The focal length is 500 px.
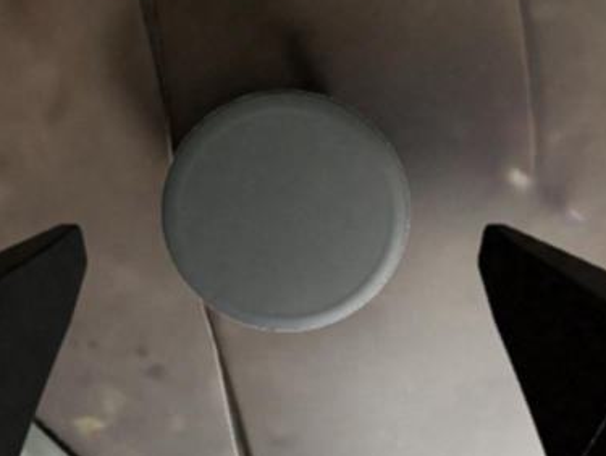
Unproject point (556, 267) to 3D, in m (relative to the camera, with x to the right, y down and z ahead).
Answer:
(0.043, 0.007, 0.076)

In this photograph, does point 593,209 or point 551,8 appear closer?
point 551,8

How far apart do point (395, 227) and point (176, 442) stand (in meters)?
0.147

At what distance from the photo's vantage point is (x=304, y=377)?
0.192m

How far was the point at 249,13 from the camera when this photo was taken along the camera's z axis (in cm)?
15.2

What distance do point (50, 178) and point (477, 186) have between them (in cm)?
15.7

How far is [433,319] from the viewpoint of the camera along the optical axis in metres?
0.186

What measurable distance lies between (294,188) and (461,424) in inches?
5.71

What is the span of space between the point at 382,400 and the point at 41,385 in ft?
0.482

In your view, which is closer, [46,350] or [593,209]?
[46,350]

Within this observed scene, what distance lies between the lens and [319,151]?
0.120m

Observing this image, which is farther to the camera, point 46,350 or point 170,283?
point 170,283

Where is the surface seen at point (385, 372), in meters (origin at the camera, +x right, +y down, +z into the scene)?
(0.033, 0.058, 0.192)

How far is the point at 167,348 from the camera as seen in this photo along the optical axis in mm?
189

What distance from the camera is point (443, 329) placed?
0.188m

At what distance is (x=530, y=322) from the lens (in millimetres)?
83

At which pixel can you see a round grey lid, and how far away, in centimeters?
[267, 172], 12.1 centimeters

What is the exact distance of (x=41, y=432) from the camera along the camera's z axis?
195 mm
